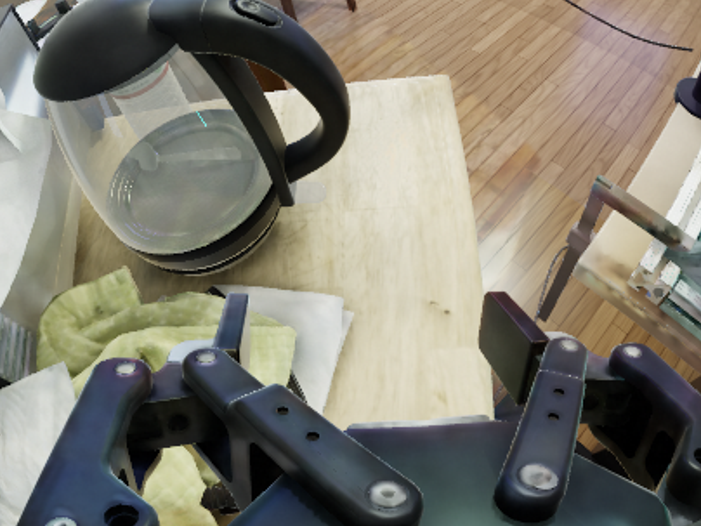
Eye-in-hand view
If you compare the surface at 58,325 and the kettle seen at 224,167, the one nearest the gripper jaws is the kettle seen at 224,167.
The gap from the gripper tips to the surface at 212,263 is around 0.236 m.
